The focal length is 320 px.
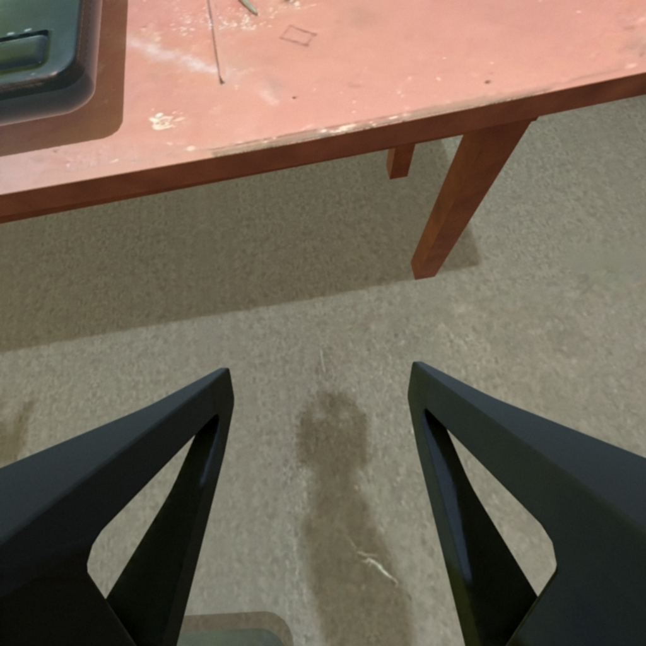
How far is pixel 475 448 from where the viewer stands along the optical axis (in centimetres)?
6.0

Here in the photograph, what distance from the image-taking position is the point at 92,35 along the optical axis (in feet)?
0.765

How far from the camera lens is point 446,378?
78mm

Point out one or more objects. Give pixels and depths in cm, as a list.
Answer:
- black rectangular panel [32,110]: 22.5 cm

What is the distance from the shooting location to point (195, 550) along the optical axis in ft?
0.252

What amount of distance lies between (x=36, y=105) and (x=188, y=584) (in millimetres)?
307

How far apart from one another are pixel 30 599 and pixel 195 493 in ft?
0.151

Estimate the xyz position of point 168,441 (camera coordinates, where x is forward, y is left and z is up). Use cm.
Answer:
(6.3, 3.0, -2.3)

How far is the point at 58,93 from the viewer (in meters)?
0.216

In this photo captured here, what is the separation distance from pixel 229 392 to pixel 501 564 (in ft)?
0.262

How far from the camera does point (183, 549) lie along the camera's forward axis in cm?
7.2

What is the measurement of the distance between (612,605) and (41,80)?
330 millimetres

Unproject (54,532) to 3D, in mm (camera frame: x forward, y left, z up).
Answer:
(38, 32, -25)

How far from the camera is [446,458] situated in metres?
0.082

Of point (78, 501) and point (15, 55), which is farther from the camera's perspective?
point (15, 55)

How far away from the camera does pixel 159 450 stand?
60 mm

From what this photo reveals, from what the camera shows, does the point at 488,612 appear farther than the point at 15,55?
No

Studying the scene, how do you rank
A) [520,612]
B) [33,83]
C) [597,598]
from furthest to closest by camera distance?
[33,83] > [520,612] > [597,598]
